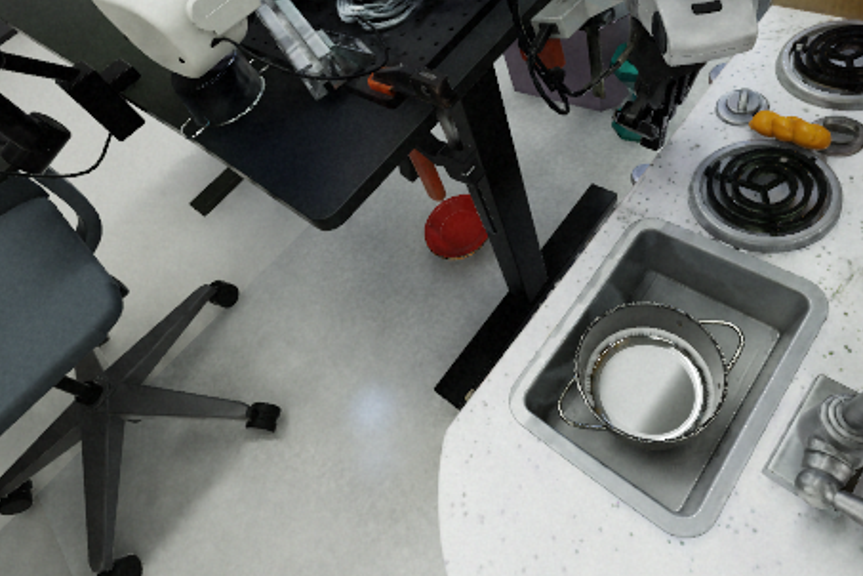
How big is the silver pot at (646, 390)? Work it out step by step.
Real size: about 13.3 cm
Opposite edges: (627, 444), (673, 307)
Size in pixels = sqrt((673 - 627)^2 + (444 - 307)^2) = 145 px
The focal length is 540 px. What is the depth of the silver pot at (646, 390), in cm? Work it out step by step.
Distance from the camera = focal length * real size / size in pixels = 540 * 13.3 / 145 = 49.5 cm
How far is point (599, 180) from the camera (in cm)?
130.6
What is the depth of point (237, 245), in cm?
152.2
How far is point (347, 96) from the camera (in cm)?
58.5
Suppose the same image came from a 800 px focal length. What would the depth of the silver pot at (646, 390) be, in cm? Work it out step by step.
Distance from the camera = focal length * real size / size in pixels = 800 * 13.3 / 145 = 73.4 cm
